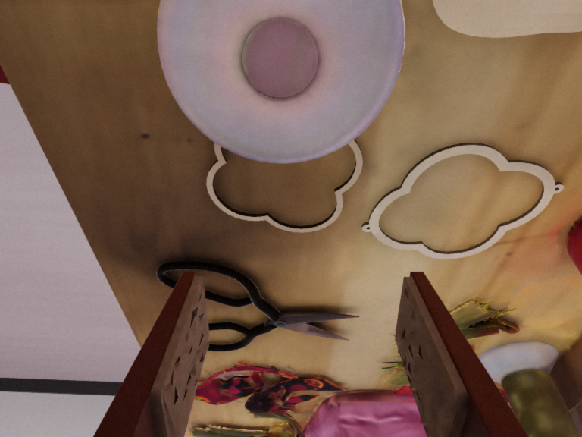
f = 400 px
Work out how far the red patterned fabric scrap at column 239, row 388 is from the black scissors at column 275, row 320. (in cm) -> 12.7 cm
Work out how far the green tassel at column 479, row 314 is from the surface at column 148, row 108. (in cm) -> 25.5 cm
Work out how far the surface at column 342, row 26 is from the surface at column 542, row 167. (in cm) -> 15.4 cm
